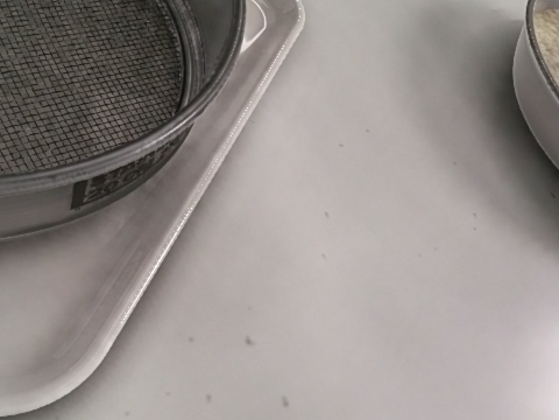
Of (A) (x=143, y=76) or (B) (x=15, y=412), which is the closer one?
(B) (x=15, y=412)

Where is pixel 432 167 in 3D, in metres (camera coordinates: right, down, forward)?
(0.082, -0.022, 0.265)

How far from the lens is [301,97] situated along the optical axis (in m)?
0.25

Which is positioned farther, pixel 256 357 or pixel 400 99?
pixel 400 99

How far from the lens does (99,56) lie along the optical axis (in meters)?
0.20

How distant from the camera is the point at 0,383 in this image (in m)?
0.13

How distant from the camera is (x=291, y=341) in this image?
0.18m

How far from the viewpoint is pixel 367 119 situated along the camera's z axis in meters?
0.26

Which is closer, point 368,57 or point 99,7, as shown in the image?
point 99,7

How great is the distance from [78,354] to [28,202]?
48mm

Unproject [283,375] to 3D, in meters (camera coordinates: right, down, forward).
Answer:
(0.001, 0.061, 0.171)

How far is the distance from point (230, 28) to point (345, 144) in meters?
0.09

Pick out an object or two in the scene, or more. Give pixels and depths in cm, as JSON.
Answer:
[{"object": "silver metal sieve", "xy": [206, 18], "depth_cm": 21.4}]

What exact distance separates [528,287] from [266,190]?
144 millimetres

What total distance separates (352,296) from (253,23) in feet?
0.51

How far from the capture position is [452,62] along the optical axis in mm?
326

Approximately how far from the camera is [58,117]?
18.5 centimetres

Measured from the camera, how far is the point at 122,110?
0.634 feet
